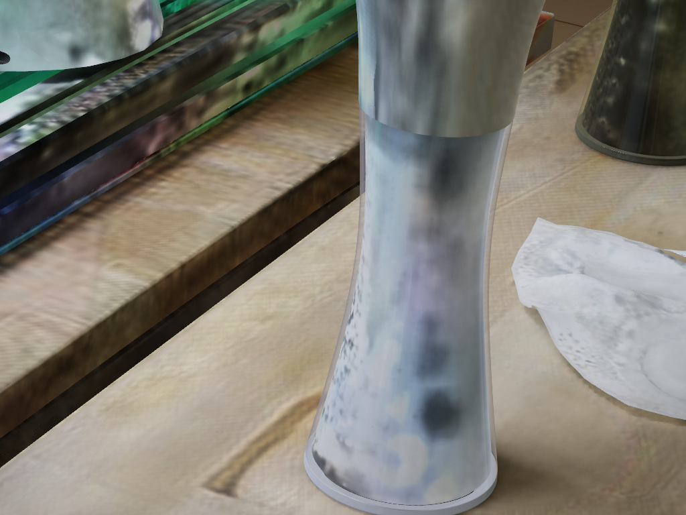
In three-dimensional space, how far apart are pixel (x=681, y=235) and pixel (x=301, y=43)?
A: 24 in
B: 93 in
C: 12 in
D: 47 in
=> C
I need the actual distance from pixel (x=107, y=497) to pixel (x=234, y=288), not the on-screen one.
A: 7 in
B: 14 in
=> B
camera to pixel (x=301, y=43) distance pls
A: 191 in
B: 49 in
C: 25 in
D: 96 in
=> B
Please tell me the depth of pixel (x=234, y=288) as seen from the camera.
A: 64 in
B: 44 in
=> B
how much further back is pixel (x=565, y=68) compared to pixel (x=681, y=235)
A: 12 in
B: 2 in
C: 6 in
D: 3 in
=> C
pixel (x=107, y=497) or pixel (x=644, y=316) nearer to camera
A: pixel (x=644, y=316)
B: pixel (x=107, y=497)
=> B
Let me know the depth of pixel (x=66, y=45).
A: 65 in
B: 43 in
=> B
